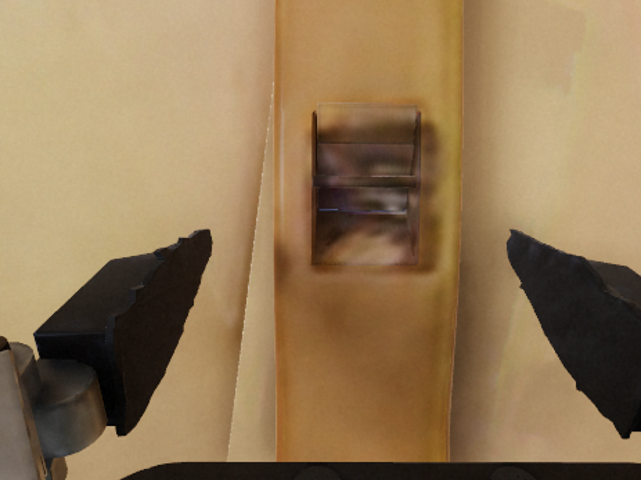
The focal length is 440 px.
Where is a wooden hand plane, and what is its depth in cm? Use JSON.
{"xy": [338, 397], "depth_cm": 13.3}
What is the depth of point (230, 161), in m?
0.17
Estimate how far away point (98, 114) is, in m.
0.17
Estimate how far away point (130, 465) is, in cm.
17.7
